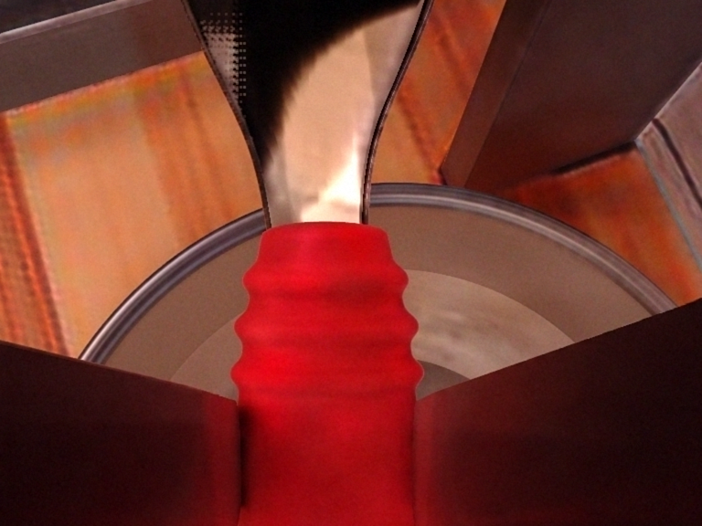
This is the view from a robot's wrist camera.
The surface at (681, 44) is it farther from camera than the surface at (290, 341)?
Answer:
Yep.
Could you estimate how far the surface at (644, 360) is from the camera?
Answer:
It's about 2.1 centimeters away.
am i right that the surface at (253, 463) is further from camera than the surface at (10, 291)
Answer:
Nope.
